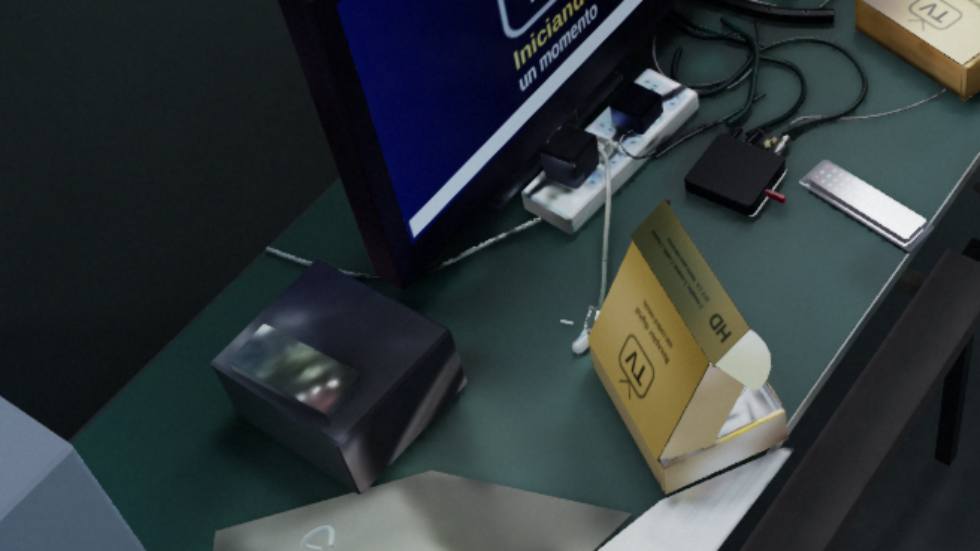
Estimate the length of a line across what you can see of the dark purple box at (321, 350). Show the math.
Physical size ≈ 24.5 cm
Edge pixels: (270, 303), (415, 438)
Size in pixels = √((415 - 270)² + (438 - 303)²) = 198 px
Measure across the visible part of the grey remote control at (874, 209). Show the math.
Physical size ≈ 18.1 cm
Edge pixels: (812, 170), (922, 239)
Size in pixels = √((922 - 812)² + (239 - 170)²) = 130 px
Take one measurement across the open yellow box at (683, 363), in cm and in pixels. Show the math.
Physical size ≈ 27.5 cm
Edge pixels: (624, 258), (739, 461)
Size in pixels = √((739 - 624)² + (461 - 258)²) = 233 px
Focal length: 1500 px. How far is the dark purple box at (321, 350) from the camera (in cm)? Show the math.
Distance = focal length × physical size / size in pixels = 1500 × 24.5 / 198 = 185.6 cm
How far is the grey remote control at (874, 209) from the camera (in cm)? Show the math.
Distance = focal length × physical size / size in pixels = 1500 × 18.1 / 130 = 208.8 cm
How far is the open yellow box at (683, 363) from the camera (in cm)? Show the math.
Distance = focal length × physical size / size in pixels = 1500 × 27.5 / 233 = 177.0 cm
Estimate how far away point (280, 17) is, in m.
1.900
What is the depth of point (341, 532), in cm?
176.1
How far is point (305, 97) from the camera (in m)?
2.005
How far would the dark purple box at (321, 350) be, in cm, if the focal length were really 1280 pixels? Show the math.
Distance = focal length × physical size / size in pixels = 1280 × 24.5 / 198 = 158.4 cm
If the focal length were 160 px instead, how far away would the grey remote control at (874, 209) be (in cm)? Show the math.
Distance = focal length × physical size / size in pixels = 160 × 18.1 / 130 = 22.3 cm
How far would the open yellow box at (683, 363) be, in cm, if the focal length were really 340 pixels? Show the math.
Distance = focal length × physical size / size in pixels = 340 × 27.5 / 233 = 40.1 cm
